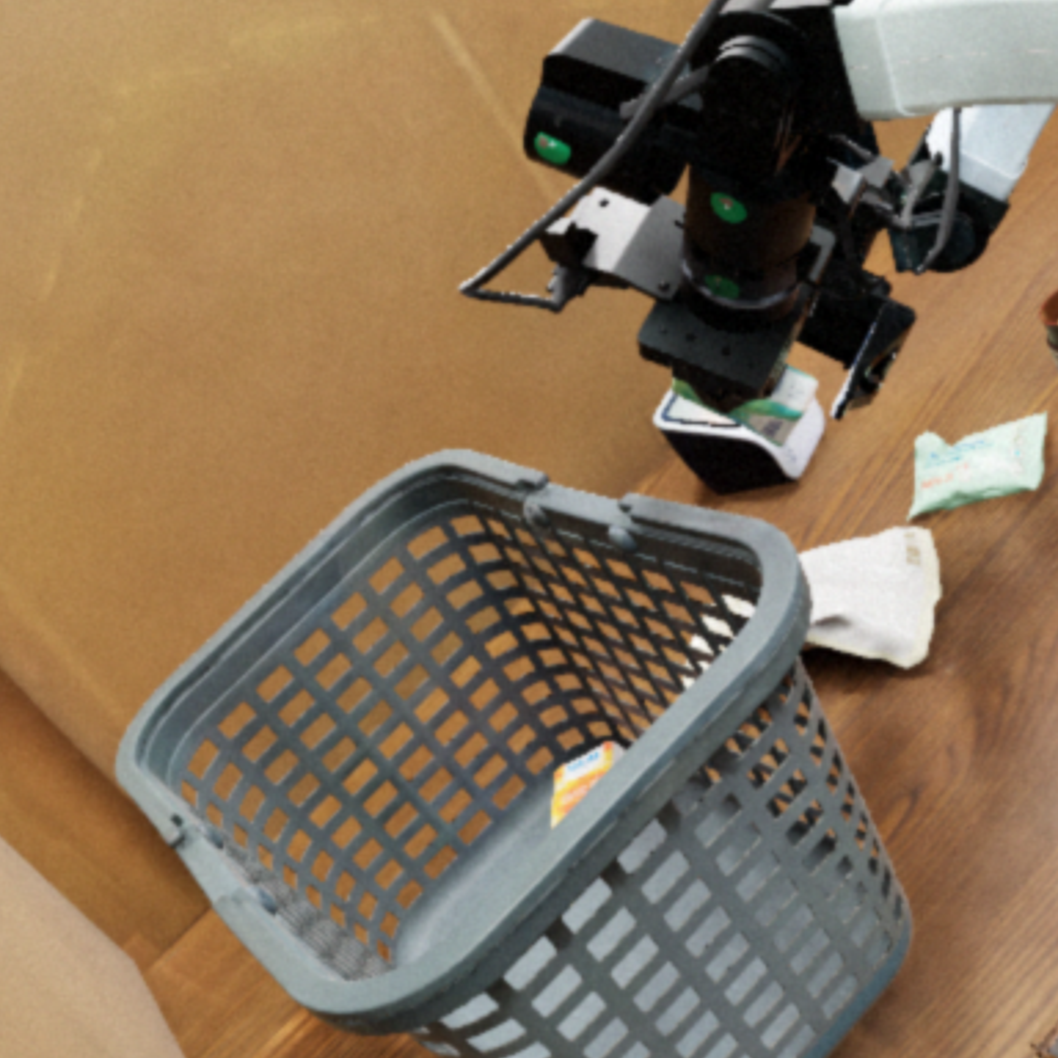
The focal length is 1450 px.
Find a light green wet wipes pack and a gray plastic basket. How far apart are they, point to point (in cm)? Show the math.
Light green wet wipes pack: pixel (943, 489), depth ≈ 106.5 cm
Gray plastic basket: pixel (557, 943), depth ≈ 59.9 cm
Offset across the image ≈ 37.1 cm
Depth offset = 106.5 - 59.9 = 46.6 cm
Straight-line distance = sqrt(offset across the image^2 + depth offset^2) = sqrt(37.1^2 + 46.6^2) = 59.6 cm
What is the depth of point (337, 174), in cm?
117.1
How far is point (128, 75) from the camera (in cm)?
106.5
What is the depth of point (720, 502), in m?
1.271
